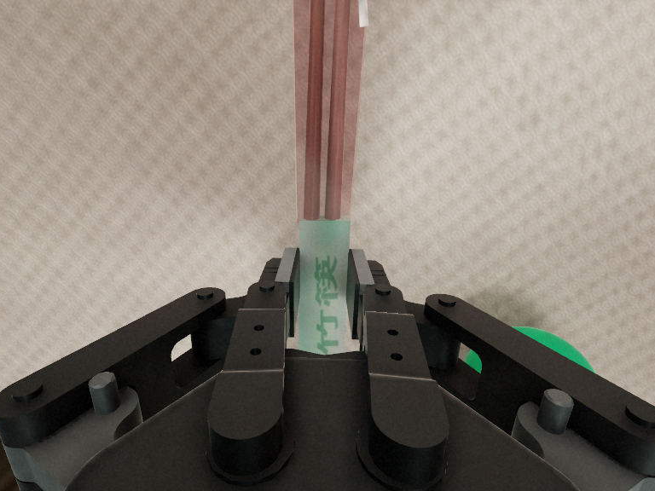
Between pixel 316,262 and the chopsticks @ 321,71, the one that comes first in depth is the chopsticks @ 321,71.
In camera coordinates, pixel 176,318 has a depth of ten centimetres.
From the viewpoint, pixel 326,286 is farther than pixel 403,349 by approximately eight centimetres.
